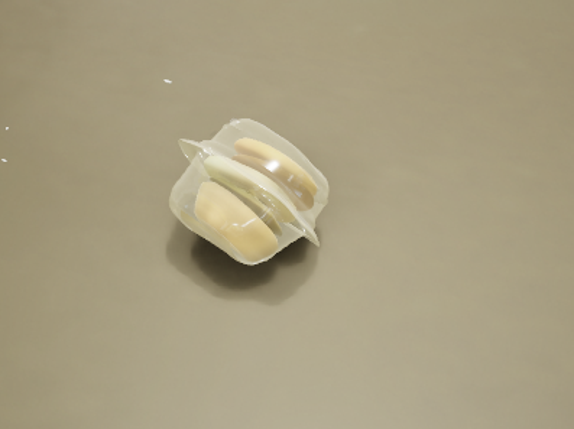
| the clear plastic package at (271, 191) observed depth | 211 millimeters |
| depth reading for the point at (548, 49) | 317 millimeters |
| the point at (531, 397) camera range | 208 millimeters |
| measured depth of the point at (496, 348) | 218 millimeters |
| which farther the point at (35, 38) vs the point at (438, 367) | The point at (35, 38) |
| dist the clear plastic package at (271, 191) to the point at (35, 38) | 141 millimeters |
